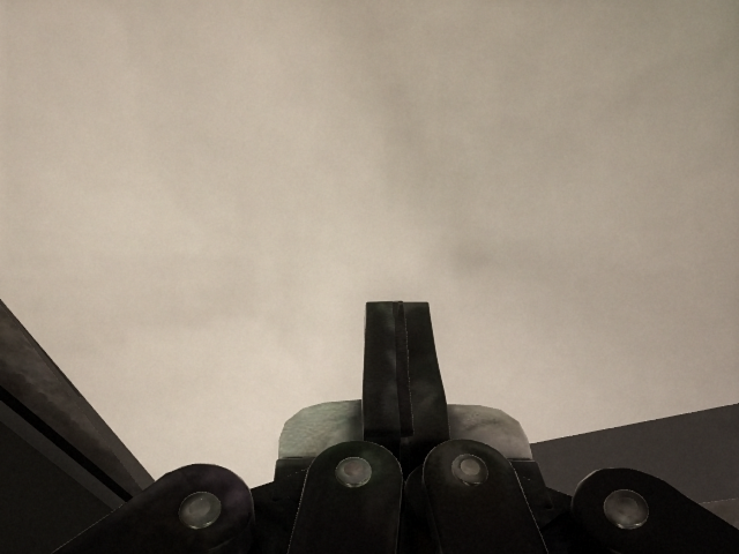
### Checking: how far is the point at x=568, y=211 from my camera right now? Answer in a sentence.
From where the picture was taken, the point at x=568, y=211 is about 139 millimetres away.

### In this photo, does the point at x=95, y=216 lie less than 330 millimetres from the point the shot was taken from?
yes

### Which is further off, the point at x=427, y=162 or the point at x=271, y=537? Answer in a sentence.
Of the point at x=427, y=162 and the point at x=271, y=537, the one sitting further away is the point at x=427, y=162.

### i need the depth for the point at x=281, y=539
Answer in a sentence.
From the viewpoint of this photo, the point at x=281, y=539 is 75 millimetres away.

### The point at x=152, y=492 is how far from the point at x=281, y=539? Answer in a sentence.
The straight-line distance between the point at x=281, y=539 and the point at x=152, y=492 is 16 millimetres.

### The point at x=152, y=492 — depth? Answer in a sentence.
From the lens, the point at x=152, y=492 is about 74 millimetres away.

### Looking at this photo, what's the depth of the point at x=107, y=543? Answer in a sentence.
The distance from the camera to the point at x=107, y=543 is 68 millimetres.

### Estimate how far the point at x=568, y=211 lies from the point at x=95, y=216 in the physical scene. Answer in a sentence.
As the crow flies, the point at x=95, y=216 to the point at x=568, y=211 is 105 millimetres.

